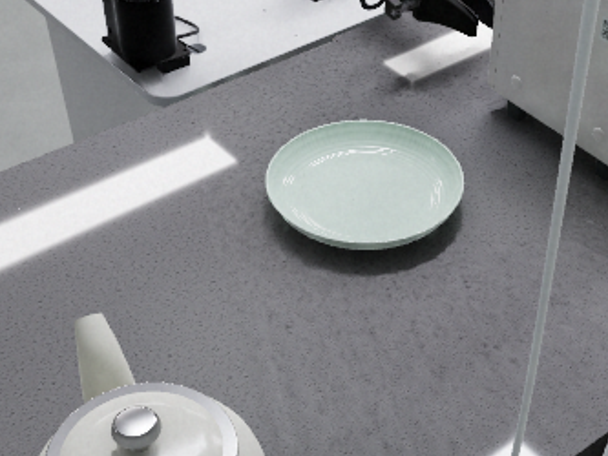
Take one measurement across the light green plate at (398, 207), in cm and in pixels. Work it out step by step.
Physical size ≈ 19.4 cm
Opposite edges: (267, 185), (463, 185)
Size in the image = 463 − 267 = 196 px
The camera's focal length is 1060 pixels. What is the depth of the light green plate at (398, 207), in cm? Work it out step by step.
Depth = focal length × physical size ÷ size in the image = 1060 × 19.4 ÷ 196 = 104.9 cm
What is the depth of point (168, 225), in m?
1.022
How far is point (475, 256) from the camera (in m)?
1.015
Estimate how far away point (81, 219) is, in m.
1.021
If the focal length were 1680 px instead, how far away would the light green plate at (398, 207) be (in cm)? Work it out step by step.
Depth = focal length × physical size ÷ size in the image = 1680 × 19.4 ÷ 196 = 166.3 cm
